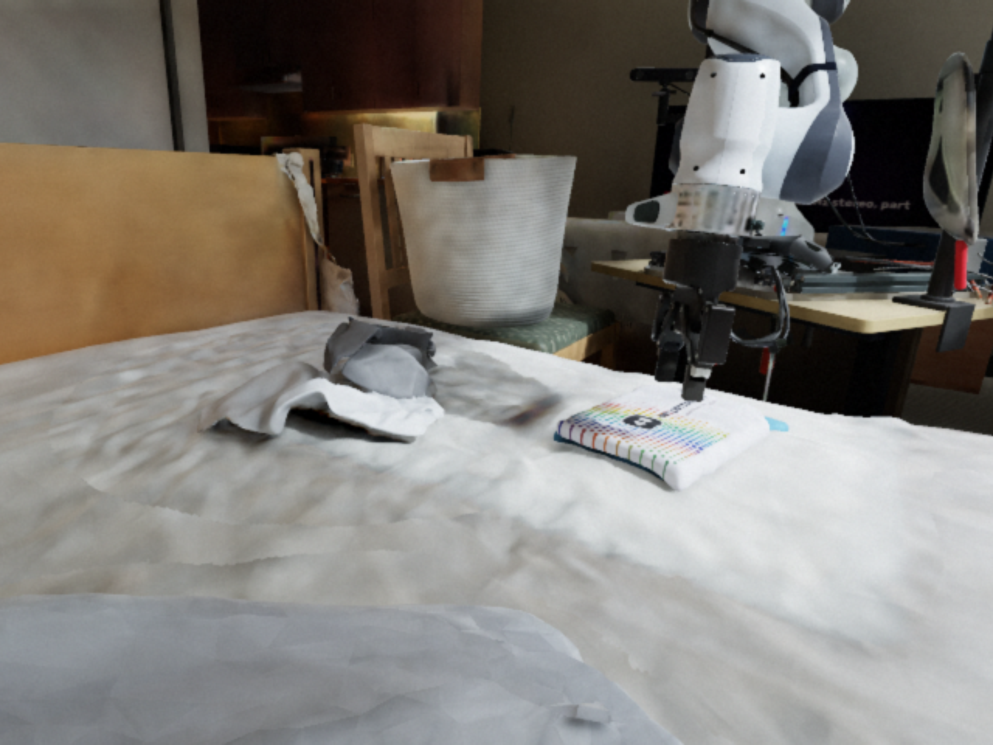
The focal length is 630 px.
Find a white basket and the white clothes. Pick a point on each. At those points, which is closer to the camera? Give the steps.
White basket: pixel (495, 222), depth ~ 128.7 cm
White clothes: pixel (345, 398), depth ~ 75.5 cm
Compare the depths: 75.5 < 128.7
Answer: white clothes
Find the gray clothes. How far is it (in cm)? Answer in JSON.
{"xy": [385, 367], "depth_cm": 84.2}
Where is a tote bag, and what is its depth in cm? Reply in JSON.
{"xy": [334, 283], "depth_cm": 149.7}
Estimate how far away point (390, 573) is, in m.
0.517
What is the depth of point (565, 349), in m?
1.385
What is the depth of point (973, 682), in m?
0.431
